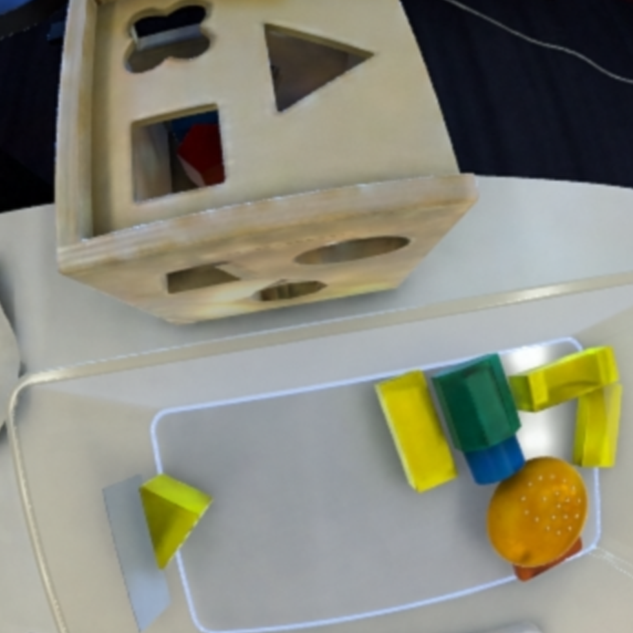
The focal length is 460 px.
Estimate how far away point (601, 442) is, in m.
0.252
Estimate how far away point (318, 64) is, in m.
0.239
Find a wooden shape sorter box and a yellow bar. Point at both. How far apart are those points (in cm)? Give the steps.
Wooden shape sorter box: pixel (321, 135), depth ≈ 15.0 cm
Yellow bar: pixel (418, 446), depth ≈ 24.4 cm
Gap across the image ≈ 14.2 cm
Depth gap = 24.4 - 15.0 = 9.4 cm
Total distance = sqrt(gap across the image^2 + depth gap^2) = sqrt(14.2^2 + 9.4^2) = 17.0 cm
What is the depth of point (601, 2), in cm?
113.3
